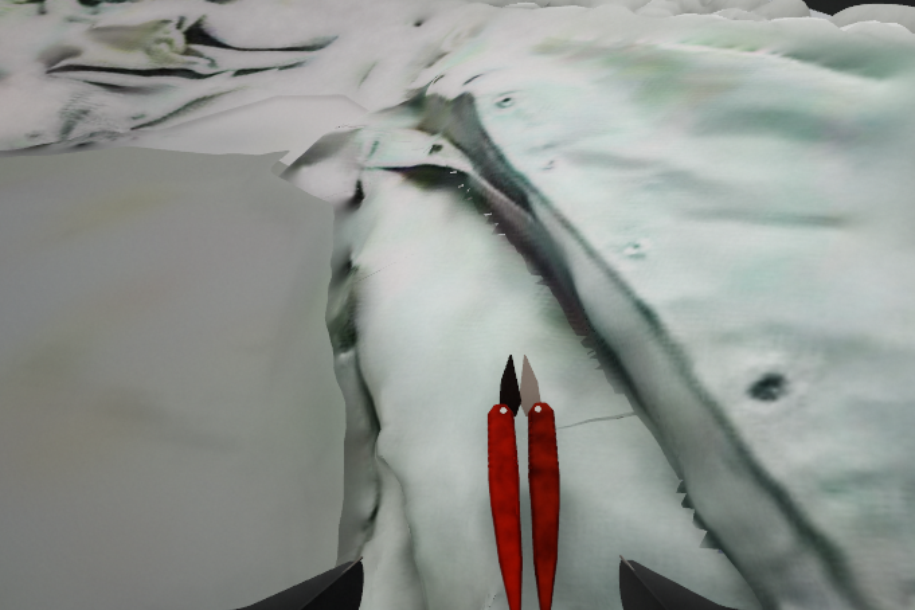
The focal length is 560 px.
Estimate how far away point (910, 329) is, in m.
0.23
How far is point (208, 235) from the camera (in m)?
0.39
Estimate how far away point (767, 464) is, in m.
0.19
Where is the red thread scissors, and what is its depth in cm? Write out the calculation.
Pixel: (546, 523)
Opposite edges: (490, 498), (559, 498)
Span in the image = 559 - 490 = 69 px
True span: about 2.5 cm
Distance = focal length * true span / span in the image = 560 * 2.5 / 69 = 20.3 cm
